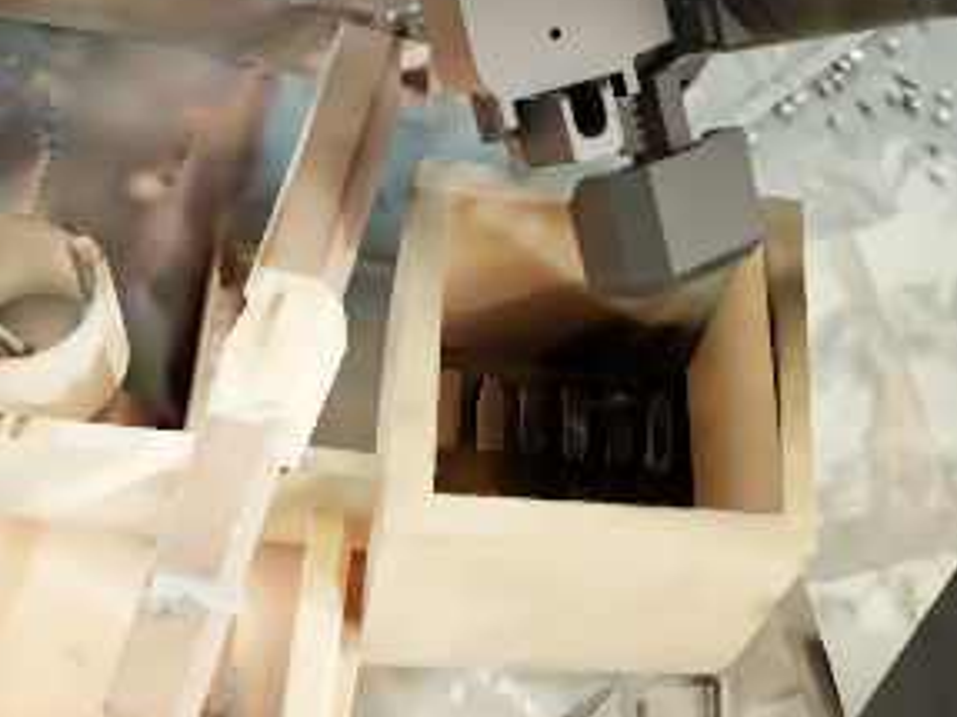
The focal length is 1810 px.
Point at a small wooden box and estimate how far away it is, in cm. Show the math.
Location: (458, 595)
Endpoints: (380, 408), (813, 447)
Span in pixels = √((813 − 380)² + (447 − 408)²) = 435 px
Actual span ≈ 14.7 cm
Distance = focal length × actual span ÷ span in pixels = 1810 × 14.7 ÷ 435 = 61.2 cm
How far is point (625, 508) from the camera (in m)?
0.60
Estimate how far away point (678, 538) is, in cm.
59.6
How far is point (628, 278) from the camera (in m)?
0.53
